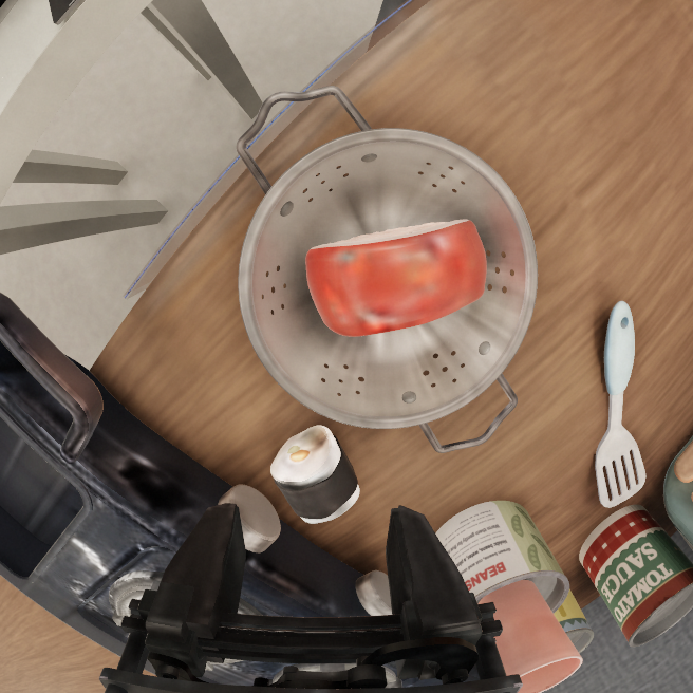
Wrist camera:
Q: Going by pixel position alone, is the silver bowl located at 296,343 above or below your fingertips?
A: Above
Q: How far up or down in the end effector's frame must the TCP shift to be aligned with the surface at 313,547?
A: Down by 67 mm
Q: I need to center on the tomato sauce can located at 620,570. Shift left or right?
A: Right
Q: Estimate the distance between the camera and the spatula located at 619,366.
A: Roughly 158 mm
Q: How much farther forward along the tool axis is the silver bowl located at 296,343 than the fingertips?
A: Roughly 34 mm
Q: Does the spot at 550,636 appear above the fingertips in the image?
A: No
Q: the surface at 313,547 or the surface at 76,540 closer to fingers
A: The surface at 313,547
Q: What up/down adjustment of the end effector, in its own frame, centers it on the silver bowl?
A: Up by 53 mm
